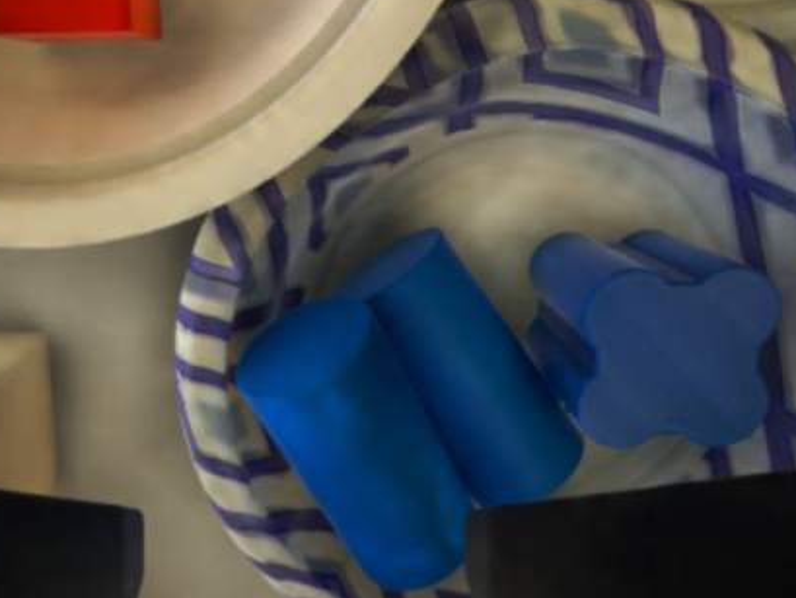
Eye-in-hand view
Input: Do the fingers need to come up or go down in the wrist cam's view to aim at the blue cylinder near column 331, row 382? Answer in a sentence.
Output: In the gripper's camera frame, the direction toward the blue cylinder near column 331, row 382 is up.
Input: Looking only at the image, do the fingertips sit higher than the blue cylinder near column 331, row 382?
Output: No.
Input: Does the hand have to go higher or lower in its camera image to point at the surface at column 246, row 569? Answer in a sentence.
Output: In the wrist camera image, pointing straight at the surface at column 246, row 569 requires the gripper to move down.
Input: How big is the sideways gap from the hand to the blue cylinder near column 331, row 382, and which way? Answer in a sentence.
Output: Measured sideways from the fingers, the position of the blue cylinder near column 331, row 382 is 0.5 cm right.
